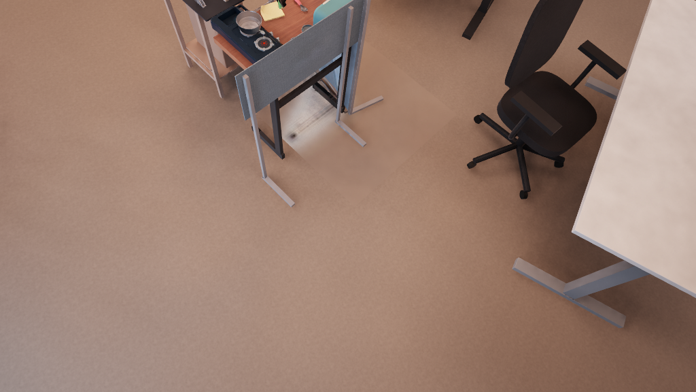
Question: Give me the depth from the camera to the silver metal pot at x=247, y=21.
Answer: Approx. 6.5 feet.

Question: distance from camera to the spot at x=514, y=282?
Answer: Approx. 7.7 feet.

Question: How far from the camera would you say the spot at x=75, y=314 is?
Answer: Approx. 6.8 feet.

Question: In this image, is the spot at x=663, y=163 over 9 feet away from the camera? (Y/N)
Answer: N.

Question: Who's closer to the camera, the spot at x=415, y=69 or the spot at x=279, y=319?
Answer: The spot at x=279, y=319.

